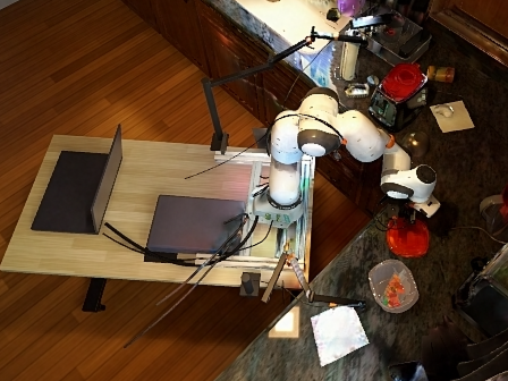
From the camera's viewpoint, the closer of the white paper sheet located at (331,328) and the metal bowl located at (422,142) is the white paper sheet.
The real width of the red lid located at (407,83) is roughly 0.14 meters.
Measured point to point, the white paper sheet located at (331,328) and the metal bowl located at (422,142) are 0.82 meters apart.
